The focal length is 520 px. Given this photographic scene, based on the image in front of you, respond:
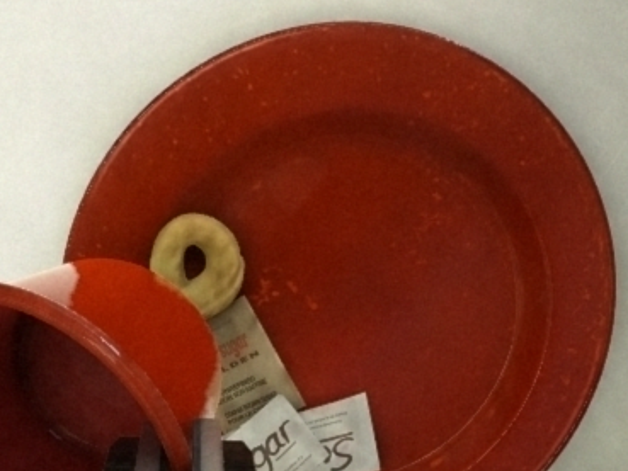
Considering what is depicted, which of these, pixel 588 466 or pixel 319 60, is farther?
pixel 588 466

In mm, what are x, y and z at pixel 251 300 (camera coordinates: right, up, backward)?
(-28, -29, -231)

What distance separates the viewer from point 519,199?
0.225 meters

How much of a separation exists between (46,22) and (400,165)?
0.586ft

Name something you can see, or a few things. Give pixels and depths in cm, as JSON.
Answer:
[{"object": "small tan biscuit", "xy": [223, 267], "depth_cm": 21.1}]

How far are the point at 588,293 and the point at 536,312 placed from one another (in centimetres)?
2.7

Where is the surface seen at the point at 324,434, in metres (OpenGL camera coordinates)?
(0.008, -0.093, -0.235)

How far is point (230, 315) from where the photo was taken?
0.229m

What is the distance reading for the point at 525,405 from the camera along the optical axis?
0.235 meters

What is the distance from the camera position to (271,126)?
0.212 m

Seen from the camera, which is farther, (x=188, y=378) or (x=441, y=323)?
(x=441, y=323)

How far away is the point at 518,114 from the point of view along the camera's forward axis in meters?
0.214

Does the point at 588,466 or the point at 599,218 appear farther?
the point at 588,466

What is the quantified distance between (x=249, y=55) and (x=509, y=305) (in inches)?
6.47

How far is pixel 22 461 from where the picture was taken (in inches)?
5.71

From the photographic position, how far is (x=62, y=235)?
223mm

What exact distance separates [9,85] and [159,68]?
0.250 feet

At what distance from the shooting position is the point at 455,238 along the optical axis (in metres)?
0.236
